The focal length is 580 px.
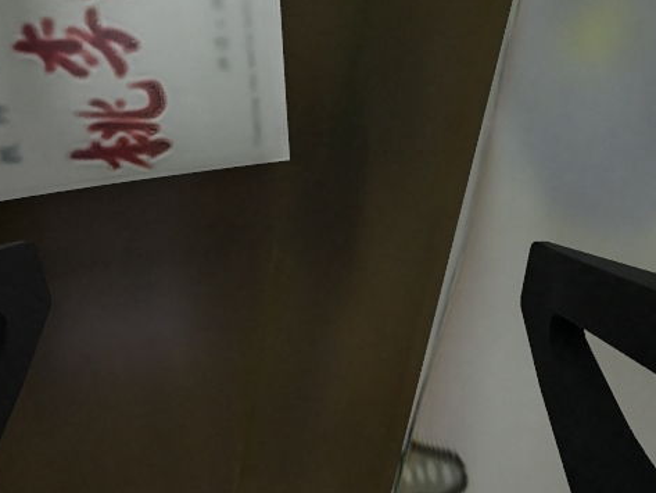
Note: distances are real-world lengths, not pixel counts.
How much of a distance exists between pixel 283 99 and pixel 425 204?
64mm

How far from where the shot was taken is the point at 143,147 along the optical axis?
0.162 m

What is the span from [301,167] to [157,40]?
0.055 metres

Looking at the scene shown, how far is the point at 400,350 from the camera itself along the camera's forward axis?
23.0 cm

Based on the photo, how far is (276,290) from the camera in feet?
0.653

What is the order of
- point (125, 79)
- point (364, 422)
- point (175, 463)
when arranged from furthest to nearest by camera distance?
point (364, 422), point (175, 463), point (125, 79)

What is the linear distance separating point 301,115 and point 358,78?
0.021 meters

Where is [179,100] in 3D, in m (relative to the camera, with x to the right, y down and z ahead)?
(-0.041, -0.040, 0.159)

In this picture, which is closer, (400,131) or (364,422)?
(400,131)

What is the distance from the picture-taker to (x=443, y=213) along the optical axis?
206 millimetres

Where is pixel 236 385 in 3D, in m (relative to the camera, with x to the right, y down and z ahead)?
(-0.033, 0.050, 0.212)

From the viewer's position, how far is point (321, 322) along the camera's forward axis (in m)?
0.211

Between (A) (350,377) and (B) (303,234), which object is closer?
(B) (303,234)

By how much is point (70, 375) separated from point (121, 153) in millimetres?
77

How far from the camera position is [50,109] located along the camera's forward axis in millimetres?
150

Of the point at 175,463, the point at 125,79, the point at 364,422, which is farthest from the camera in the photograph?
the point at 364,422

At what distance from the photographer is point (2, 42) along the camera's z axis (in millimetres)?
140

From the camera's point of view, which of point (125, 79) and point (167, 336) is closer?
point (125, 79)

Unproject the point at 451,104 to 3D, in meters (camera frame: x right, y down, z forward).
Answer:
(0.040, -0.046, 0.188)

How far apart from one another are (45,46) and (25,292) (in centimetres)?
7.2

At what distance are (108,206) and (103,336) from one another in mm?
45

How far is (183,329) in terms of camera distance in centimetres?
19.4

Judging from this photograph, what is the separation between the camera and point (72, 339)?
183 mm
